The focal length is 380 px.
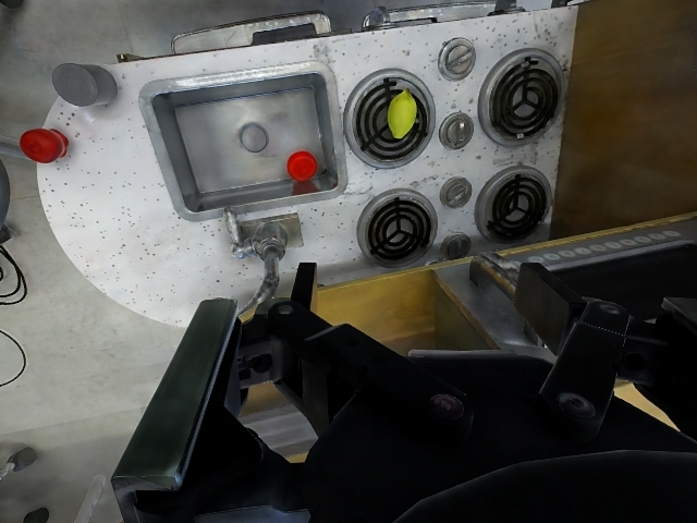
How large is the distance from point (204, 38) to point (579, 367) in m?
0.660

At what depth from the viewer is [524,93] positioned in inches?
21.69

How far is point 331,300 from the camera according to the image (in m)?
0.367

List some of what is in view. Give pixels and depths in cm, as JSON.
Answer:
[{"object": "sink basin", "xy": [248, 109], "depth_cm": 56.4}, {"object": "tap lever", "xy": [232, 226], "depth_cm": 52.9}, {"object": "red toy", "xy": [43, 150], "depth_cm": 44.1}, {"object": "stove knob", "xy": [453, 59], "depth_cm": 51.5}, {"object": "yellow green lemon toy", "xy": [405, 110], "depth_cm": 49.3}, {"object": "grey cylinder", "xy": [101, 83], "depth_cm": 42.4}]

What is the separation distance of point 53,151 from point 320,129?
0.346 m

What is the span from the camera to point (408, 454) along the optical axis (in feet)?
0.228

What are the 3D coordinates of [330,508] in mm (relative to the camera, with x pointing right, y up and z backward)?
(-3, -41, -63)

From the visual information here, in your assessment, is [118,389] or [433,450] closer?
[433,450]

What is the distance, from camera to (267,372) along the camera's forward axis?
0.384 ft

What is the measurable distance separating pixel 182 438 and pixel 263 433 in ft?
1.175

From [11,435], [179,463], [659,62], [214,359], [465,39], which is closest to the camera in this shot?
[179,463]

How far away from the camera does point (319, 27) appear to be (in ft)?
1.940

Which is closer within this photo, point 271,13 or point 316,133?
point 316,133

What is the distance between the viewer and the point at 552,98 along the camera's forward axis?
561mm

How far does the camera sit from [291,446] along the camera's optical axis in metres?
0.371

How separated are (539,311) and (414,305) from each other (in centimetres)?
24.7

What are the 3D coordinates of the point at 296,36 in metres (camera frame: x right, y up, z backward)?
(-0.131, 0.569, -0.961)

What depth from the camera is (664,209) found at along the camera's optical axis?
18.09 inches
